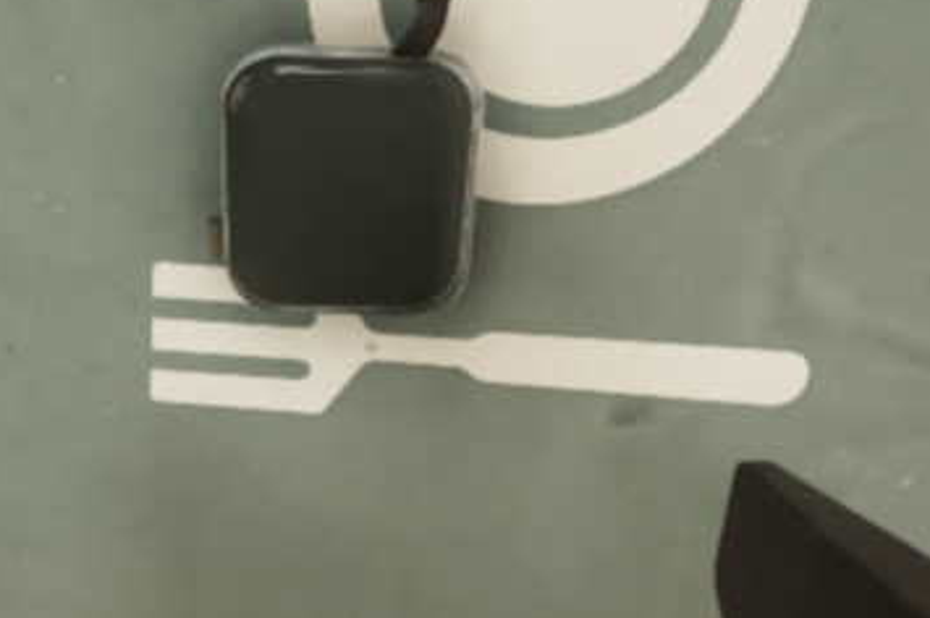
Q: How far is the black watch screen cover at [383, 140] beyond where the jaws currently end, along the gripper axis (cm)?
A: 7.9 centimetres.
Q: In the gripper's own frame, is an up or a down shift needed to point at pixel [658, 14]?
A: Up.
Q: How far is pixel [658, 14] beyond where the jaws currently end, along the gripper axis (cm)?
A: 9.2 centimetres.
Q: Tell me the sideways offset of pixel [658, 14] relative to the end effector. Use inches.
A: Right: 1.9 inches.
